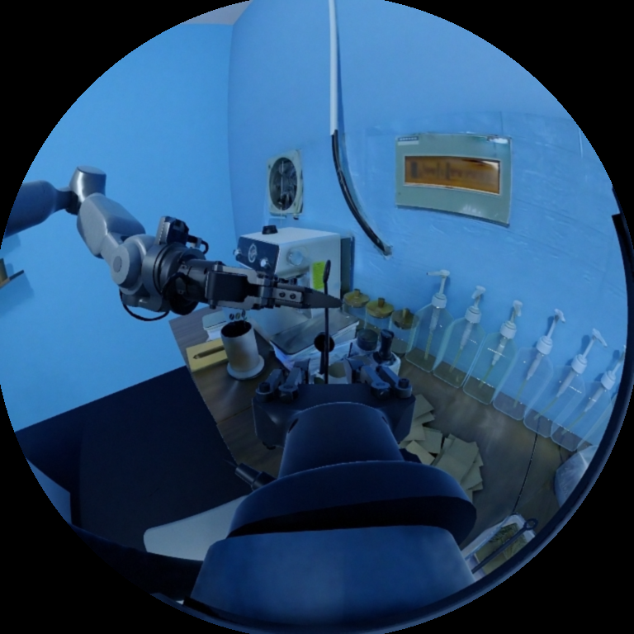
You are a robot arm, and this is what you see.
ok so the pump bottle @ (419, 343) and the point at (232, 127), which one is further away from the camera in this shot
the point at (232, 127)
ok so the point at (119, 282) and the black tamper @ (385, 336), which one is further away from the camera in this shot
the black tamper @ (385, 336)
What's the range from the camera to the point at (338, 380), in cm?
47.9 cm
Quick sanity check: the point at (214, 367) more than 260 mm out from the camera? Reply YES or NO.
YES
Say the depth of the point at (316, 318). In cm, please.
71.4 cm
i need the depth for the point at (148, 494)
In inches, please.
27.6 in
